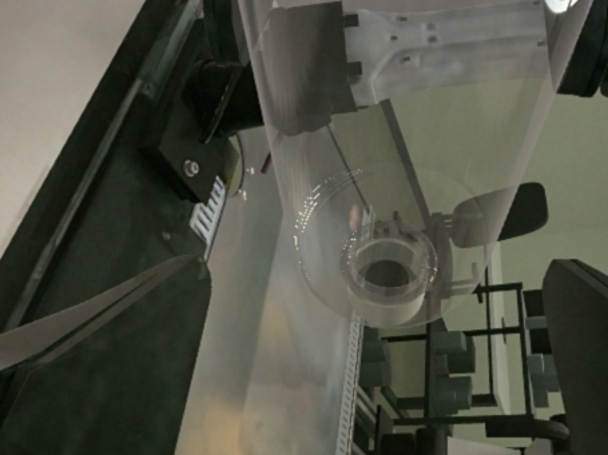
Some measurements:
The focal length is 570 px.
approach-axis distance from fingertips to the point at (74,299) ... 4 inches
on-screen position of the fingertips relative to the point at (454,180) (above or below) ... below
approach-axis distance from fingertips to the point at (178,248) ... 7 inches
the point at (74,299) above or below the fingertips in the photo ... below
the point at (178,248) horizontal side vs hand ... left
